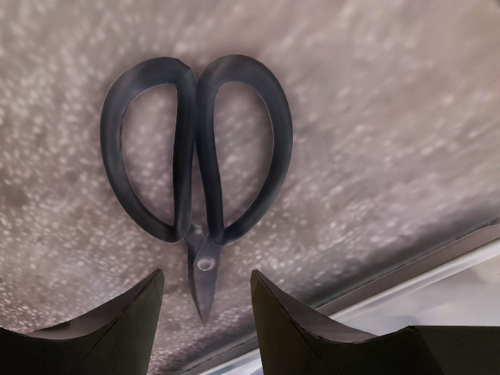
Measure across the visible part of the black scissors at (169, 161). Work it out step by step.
Physical size ≈ 8.3 cm
Opposite edges: (100, 124), (266, 213)
Size in pixels = √((266 - 100)² + (213 - 124)²) = 188 px
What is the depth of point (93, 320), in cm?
7.9
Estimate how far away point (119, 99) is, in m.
0.10
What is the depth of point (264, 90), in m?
0.10
